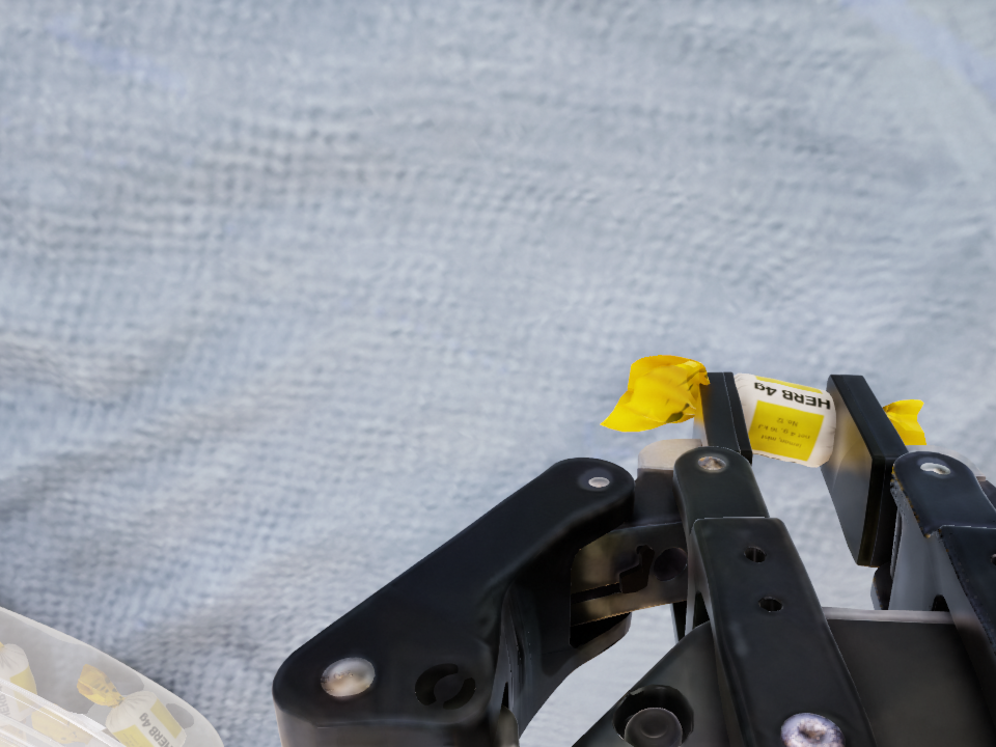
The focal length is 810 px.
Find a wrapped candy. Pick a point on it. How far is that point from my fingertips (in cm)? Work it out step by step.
Where the fingertips would meet: at (773, 417), depth ≈ 17.2 cm
Wrapped candy: at (808, 427), depth ≈ 16.0 cm
Forward = object depth − fingertip depth = 16.0 − 17.2 = -1.2 cm
Right of the fingertips ≈ 0.5 cm
Down from the fingertips ≈ 0.1 cm
Total distance = √(forward² + right² + down²) = √((-1.2)² + 0.5² + 0.1²) = 1.3 cm
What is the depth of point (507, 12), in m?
0.194
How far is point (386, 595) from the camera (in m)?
0.097
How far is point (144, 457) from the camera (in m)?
0.242
